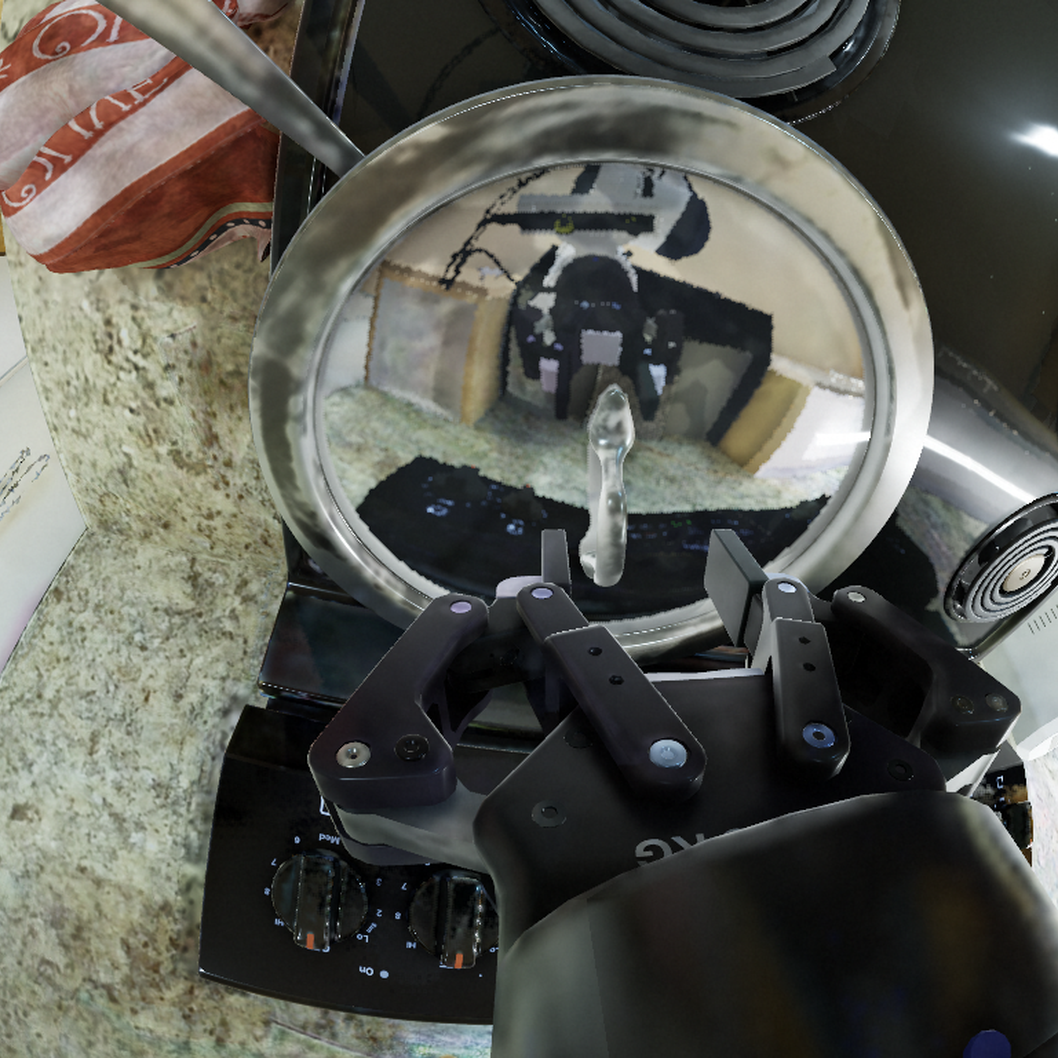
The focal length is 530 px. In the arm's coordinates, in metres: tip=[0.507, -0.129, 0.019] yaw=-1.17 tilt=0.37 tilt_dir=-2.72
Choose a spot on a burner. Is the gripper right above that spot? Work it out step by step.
Burner: at (813, 55)
Spot straight below the gripper: (626, 498)
Offset right in the image ~ 0.078 m
Offset up in the image ~ 0.167 m
Image right, in the arm's axes = (cos(yaw), sin(yaw)) = (cos(-1.17), sin(-1.17)) = (0.390, -0.921)
Image up, in the arm's axes = (-sin(yaw), cos(yaw)) = (0.921, 0.390)
Move = offset right * image right + offset up * image up = 0.078 * (0.390, -0.921) + 0.167 * (0.921, 0.390) = (0.184, -0.007) m
Target = tip + move = (0.507, -0.129) + (0.184, -0.007) = (0.691, -0.136) m
Distance to move = sqrt(0.184**2 + (-0.007)**2) = 0.184 m
Lined up (within 0.02 m)? 0.184 >= 0.02, so no
